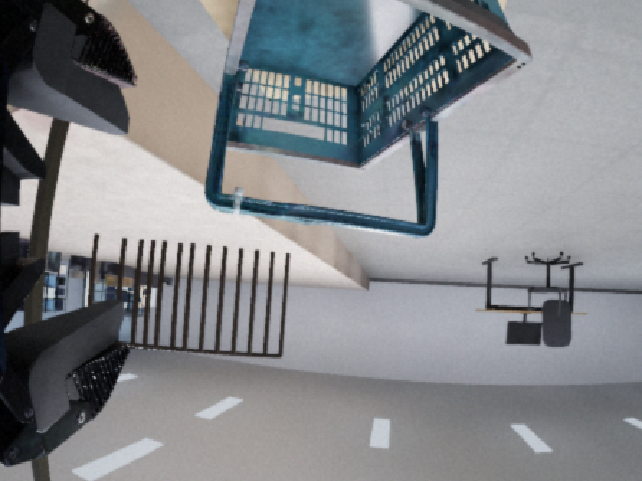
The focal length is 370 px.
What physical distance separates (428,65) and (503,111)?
3.634ft

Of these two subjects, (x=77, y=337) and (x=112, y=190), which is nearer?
(x=77, y=337)

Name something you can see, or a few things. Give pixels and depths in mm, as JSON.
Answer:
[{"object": "blue basket", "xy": [338, 29], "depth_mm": 369}]

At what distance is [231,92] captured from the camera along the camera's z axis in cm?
26.9

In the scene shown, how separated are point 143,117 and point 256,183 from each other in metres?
0.83

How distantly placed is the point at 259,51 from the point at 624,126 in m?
1.48

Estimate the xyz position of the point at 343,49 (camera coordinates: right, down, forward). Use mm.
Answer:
(33, -233, 406)

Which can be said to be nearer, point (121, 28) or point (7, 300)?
point (7, 300)

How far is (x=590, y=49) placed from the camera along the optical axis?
2.506 feet

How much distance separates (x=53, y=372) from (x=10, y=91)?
9.3 cm

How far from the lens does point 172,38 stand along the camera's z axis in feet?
2.96

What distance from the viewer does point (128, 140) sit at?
0.79 m

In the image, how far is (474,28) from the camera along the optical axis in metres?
0.20

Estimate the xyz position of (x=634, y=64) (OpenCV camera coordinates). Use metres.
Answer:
(0.973, -0.548, 0.745)

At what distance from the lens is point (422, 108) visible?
0.33 m

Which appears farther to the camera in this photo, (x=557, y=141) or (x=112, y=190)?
(x=557, y=141)

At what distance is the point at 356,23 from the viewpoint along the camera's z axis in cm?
35.8

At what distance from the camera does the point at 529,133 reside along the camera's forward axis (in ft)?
4.37
